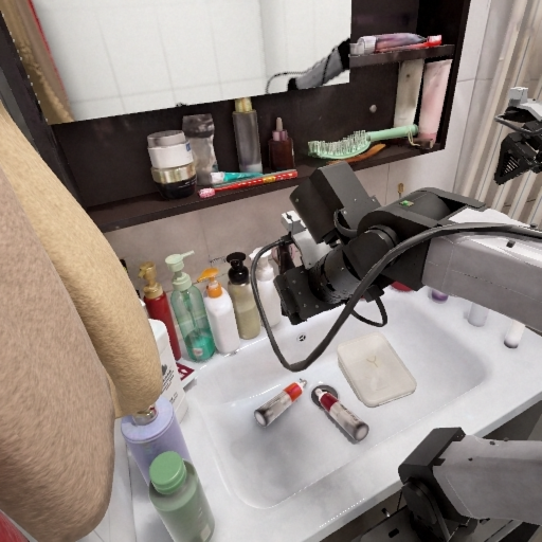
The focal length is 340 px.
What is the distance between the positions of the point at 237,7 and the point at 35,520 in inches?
22.84

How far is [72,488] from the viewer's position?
0.572 feet

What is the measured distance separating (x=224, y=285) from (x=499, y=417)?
23.47 inches

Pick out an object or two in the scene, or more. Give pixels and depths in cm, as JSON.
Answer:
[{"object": "red silver bottle", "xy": [353, 429], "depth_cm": 67.3}, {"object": "black gold cream jar", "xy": [166, 191], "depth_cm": 57.5}, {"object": "mint green hair brush", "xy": [367, 137], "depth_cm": 70.5}, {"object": "white plastic box", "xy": [376, 359], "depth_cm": 79.5}, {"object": "cream tube", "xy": [403, 108], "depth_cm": 73.9}, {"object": "green pump bottle", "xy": [195, 339], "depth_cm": 69.6}]

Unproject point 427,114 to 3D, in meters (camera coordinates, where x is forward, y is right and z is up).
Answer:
(0.710, 0.327, 0.327)

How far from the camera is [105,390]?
0.245 m

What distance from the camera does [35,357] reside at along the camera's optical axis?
163 millimetres

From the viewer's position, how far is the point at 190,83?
0.488m

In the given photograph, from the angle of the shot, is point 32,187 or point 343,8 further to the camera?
point 343,8

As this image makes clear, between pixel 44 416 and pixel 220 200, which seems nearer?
pixel 44 416

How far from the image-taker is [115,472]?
1.555 ft

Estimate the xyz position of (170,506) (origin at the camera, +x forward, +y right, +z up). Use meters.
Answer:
(0.383, -0.113, -0.266)

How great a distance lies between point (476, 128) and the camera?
2.943 ft

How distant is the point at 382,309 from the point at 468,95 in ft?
2.697

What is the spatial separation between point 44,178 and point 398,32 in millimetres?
746

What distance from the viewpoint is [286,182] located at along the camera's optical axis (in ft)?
2.065

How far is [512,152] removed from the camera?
561 millimetres

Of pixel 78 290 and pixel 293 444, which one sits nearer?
pixel 78 290
